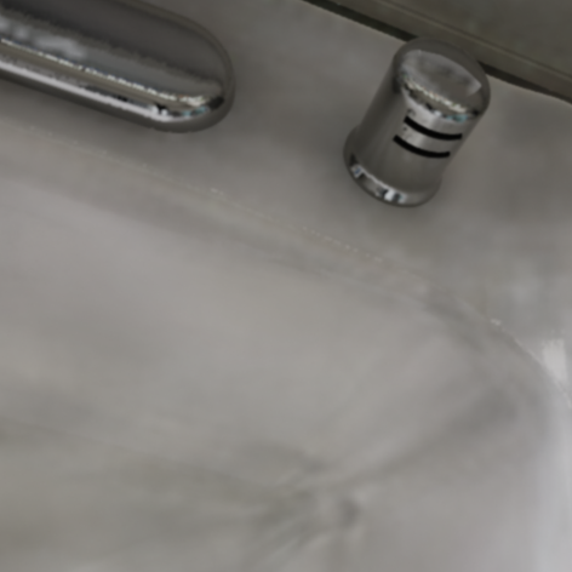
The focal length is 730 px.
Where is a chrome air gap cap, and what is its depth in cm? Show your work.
Pixel: (399, 125)
Edges: (373, 97), (460, 147)
Size in pixels = √((460 − 373)² + (147 − 97)²) = 100 px
Real size ≈ 4.0 cm
Depth = focal length × real size ÷ size in pixels = 730 × 4.0 ÷ 100 = 29.2 cm
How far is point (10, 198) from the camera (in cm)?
27.6
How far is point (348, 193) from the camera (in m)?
0.30
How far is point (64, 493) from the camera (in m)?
0.40
